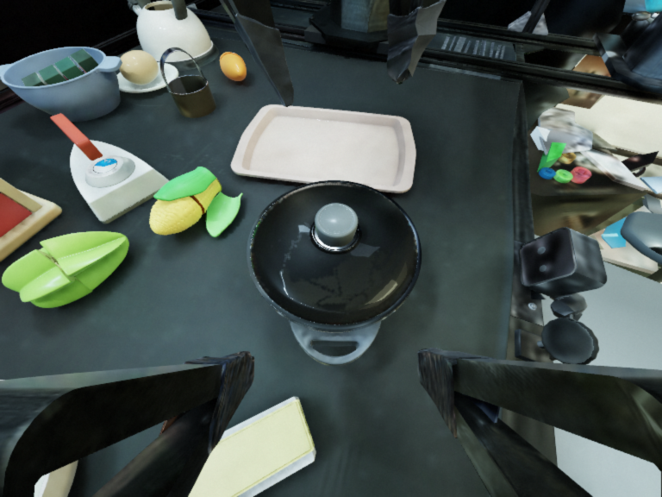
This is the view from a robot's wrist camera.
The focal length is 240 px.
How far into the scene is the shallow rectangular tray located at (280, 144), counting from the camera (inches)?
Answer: 12.8 in
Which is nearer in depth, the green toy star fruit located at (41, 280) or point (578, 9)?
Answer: The green toy star fruit located at (41, 280)
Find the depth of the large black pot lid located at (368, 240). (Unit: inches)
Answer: 6.3 in
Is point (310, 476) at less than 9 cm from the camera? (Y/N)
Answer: N
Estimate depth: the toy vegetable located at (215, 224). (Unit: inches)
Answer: 9.9 in
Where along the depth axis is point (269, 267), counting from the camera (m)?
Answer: 0.151 m
